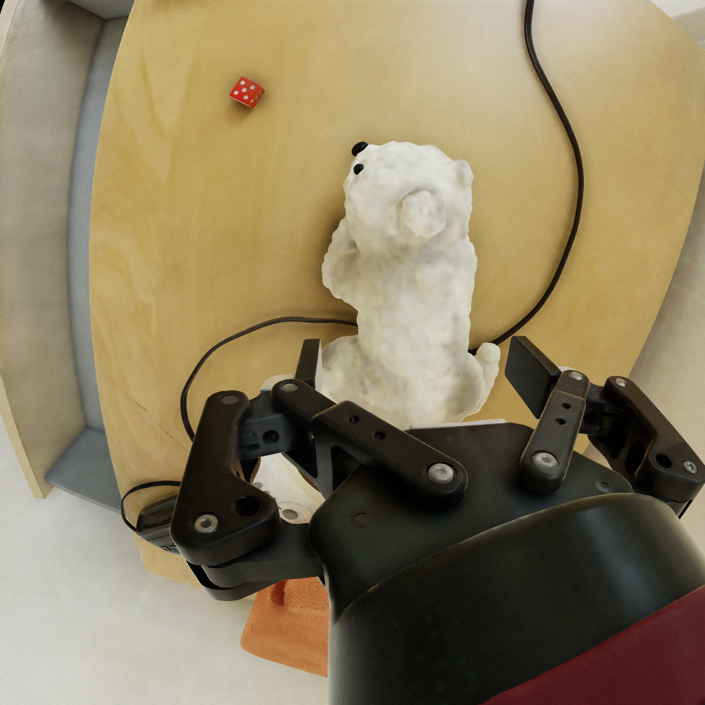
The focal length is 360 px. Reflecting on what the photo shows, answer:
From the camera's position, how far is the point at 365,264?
6.79 inches

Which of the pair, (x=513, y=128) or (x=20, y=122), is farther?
(x=20, y=122)

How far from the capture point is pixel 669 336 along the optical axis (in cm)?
25.8

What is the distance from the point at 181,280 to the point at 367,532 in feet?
0.740

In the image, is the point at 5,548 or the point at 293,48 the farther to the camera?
the point at 5,548

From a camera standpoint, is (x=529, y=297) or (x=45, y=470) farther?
(x=45, y=470)

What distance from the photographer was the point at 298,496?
28.3cm

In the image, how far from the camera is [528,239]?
22.3 cm

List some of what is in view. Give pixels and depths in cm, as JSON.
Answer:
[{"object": "black power cord", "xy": [569, 128], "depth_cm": 18.3}, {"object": "white plush animal", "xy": [383, 272], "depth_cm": 16.5}, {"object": "small red die", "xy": [242, 91], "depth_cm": 16.8}]

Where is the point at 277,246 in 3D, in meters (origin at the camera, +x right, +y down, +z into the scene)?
(-0.049, -0.069, 0.226)

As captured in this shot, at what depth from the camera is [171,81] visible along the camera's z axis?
0.171m

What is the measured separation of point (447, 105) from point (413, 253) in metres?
0.118

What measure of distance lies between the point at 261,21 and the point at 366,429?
0.246 metres

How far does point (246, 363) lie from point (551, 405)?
0.219 meters

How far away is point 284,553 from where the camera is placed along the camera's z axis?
6.8cm

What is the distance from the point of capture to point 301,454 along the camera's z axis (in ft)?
0.382

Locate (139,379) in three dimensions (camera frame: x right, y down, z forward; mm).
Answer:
(-179, 23, 269)

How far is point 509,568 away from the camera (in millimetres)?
35
